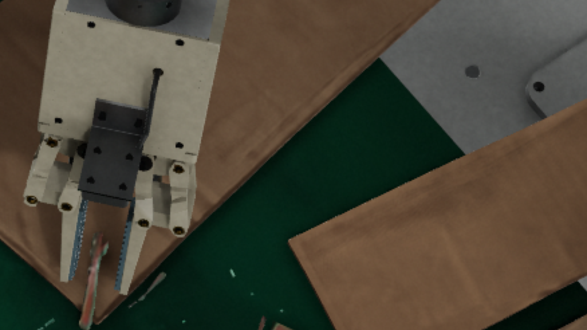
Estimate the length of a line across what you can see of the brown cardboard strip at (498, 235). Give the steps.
True size ≈ 9.4 cm
Edges: (460, 157), (532, 304)
Apparent size = √((532 − 460)² + (304 − 157)²) = 164 px
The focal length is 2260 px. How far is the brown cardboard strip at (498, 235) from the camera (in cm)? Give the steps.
Distance = focal length × true size ÷ apparent size = 2260 × 9.4 ÷ 164 = 129.5 cm
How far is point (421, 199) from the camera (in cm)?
126.0
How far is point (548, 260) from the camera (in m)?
1.24
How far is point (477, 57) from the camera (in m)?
1.76
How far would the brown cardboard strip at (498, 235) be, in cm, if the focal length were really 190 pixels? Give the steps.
Distance = focal length × true size ÷ apparent size = 190 × 9.4 ÷ 164 = 10.9 cm
